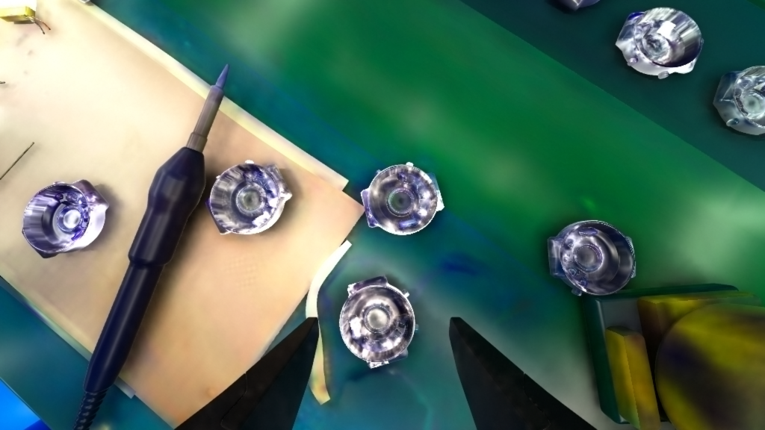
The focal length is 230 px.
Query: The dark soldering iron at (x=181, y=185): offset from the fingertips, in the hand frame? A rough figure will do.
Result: Getting the fingertips onto the dark soldering iron requires moving 12 cm left, 6 cm up and 5 cm forward.
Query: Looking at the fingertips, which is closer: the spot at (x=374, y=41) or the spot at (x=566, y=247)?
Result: Between the spot at (x=374, y=41) and the spot at (x=566, y=247), my fingertips are closest to the spot at (x=566, y=247).
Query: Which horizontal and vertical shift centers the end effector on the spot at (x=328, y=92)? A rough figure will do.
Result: Aiming the tool tip at the spot at (x=328, y=92) without moving forward requires 4 cm left and 12 cm up.
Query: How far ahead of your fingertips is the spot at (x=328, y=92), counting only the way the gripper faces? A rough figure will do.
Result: The remaining forward travel before the fingers are even with the spot at (x=328, y=92) is 10 cm.
